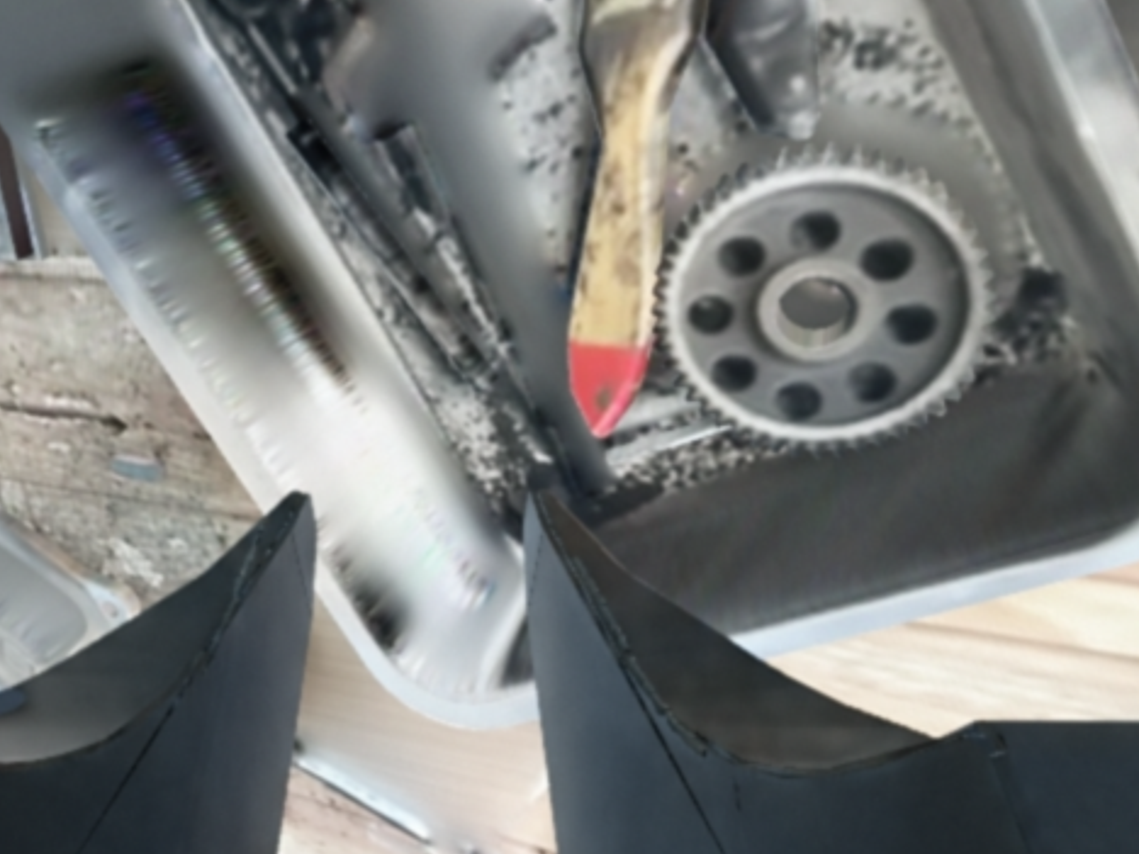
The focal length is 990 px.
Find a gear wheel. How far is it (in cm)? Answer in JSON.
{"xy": [821, 402], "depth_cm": 22.8}
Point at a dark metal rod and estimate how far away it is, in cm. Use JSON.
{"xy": [453, 349], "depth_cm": 26.4}
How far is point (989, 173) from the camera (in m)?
0.208
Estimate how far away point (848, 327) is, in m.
0.219
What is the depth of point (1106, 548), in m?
0.186
